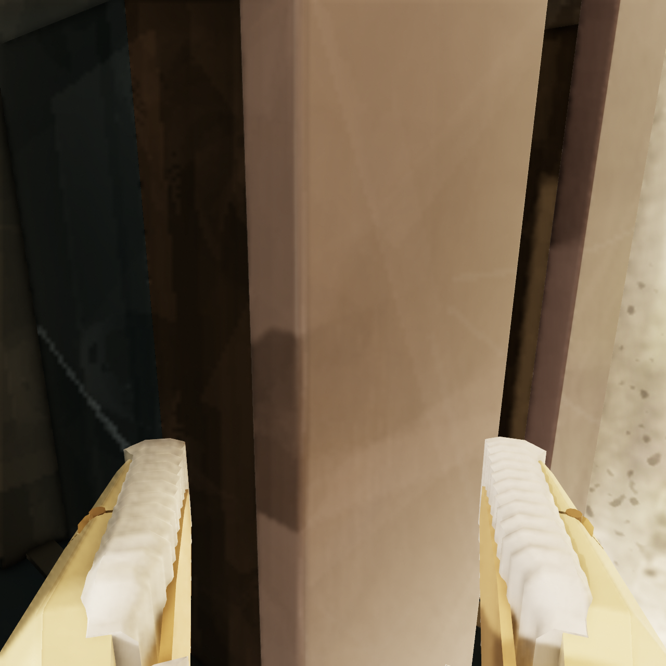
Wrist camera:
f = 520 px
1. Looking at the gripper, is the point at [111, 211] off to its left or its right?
Easy: left.
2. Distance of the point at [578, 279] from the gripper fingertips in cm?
Around 21.2 centimeters to the point at [578, 279].
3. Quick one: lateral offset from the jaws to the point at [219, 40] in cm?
Roughly 6.2 centimeters to the left.
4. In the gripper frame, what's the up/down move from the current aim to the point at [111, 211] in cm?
You need 6.8 centimeters up.
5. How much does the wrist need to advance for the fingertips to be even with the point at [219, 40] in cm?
I'd say 16.8 centimeters.
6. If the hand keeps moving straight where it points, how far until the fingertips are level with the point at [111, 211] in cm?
25.7 centimeters in the pointing direction.
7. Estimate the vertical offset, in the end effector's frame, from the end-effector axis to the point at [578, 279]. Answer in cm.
Move the gripper 3.4 centimeters up.
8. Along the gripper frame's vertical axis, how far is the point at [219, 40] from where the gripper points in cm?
Offset is 16.2 centimeters up.
